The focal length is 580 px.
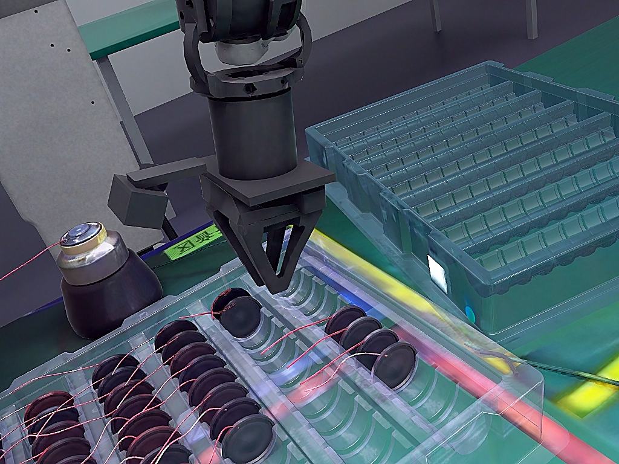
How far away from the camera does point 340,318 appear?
1.475 feet

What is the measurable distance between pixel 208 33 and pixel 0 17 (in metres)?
0.54

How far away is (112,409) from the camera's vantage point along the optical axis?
0.44 meters

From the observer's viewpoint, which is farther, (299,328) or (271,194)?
(299,328)

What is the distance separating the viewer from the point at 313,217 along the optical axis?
1.385ft

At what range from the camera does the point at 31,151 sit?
81.8 cm

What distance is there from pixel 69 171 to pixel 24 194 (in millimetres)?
70

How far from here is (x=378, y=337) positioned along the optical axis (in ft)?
1.38

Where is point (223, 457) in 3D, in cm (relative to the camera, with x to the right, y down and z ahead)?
(-5.6, 14.7, 37.8)

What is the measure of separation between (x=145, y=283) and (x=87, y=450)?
19.4 cm

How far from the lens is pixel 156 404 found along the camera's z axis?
1.426 ft

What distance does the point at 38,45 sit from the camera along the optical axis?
77.7 cm

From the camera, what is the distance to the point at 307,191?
401 mm

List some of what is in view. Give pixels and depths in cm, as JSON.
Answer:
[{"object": "speaker", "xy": [178, 325], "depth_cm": 49.2}]

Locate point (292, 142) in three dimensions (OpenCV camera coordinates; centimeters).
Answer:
(-1.2, -6.1, 39.9)

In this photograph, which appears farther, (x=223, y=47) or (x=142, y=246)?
(x=142, y=246)

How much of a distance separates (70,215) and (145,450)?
1.866 ft

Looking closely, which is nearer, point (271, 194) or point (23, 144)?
point (271, 194)
